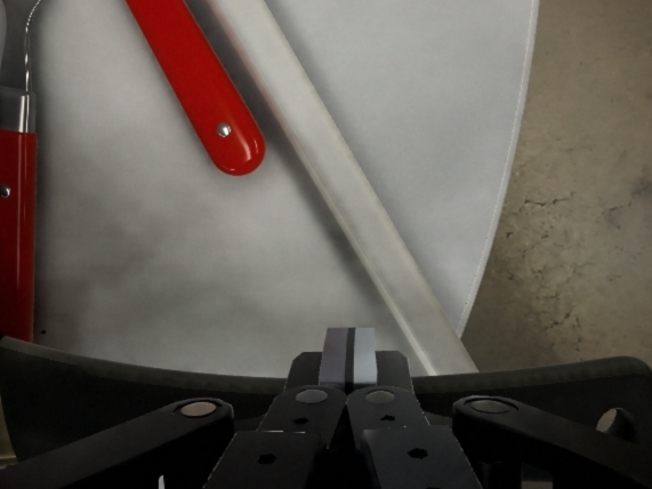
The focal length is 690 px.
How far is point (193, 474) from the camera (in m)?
0.107
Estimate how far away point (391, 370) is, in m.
0.143
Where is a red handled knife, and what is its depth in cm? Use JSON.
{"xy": [219, 107], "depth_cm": 22.3}
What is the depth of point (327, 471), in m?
0.098
